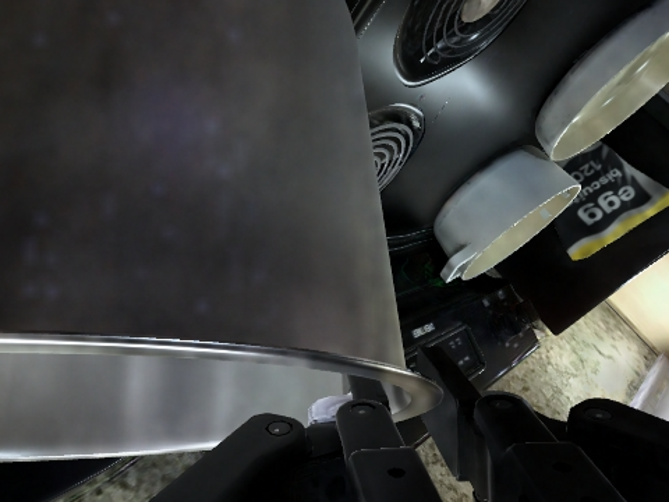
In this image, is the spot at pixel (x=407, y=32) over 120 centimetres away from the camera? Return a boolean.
False
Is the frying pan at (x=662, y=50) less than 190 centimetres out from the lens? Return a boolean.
True
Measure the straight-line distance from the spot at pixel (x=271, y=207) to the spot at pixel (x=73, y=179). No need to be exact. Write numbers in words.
Three centimetres.
